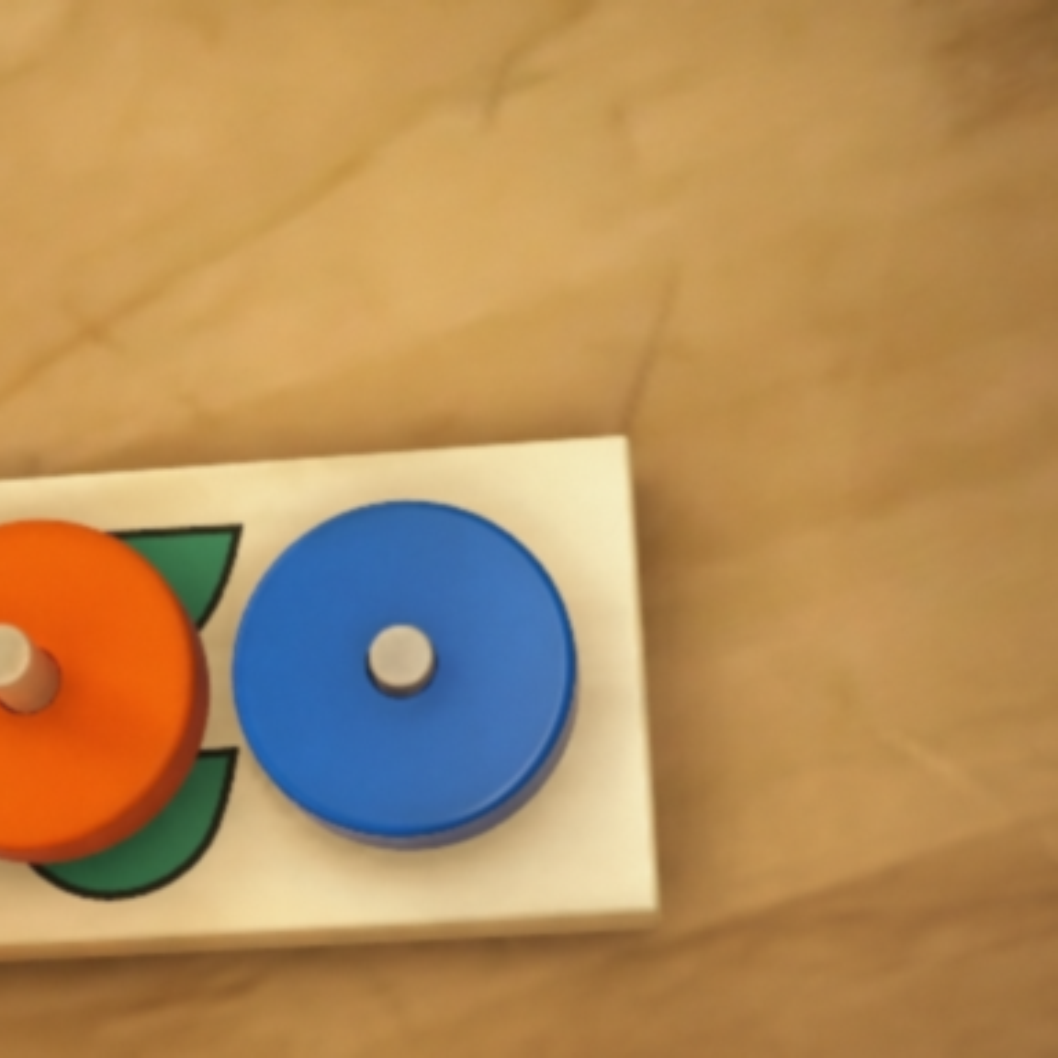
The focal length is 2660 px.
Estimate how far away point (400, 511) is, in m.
0.285
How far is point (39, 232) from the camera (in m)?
0.325
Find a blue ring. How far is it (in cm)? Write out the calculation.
Location: (320, 687)
Edge pixels: (285, 551), (531, 797)
Apparent span = sqrt((531 - 285)**2 + (797 - 551)**2) = 348 px
Physical span ~ 3.7 cm
Depth = focal length * physical span / apparent span = 2660 * 3.7 / 348 = 28.3 cm
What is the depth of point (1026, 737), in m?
0.291
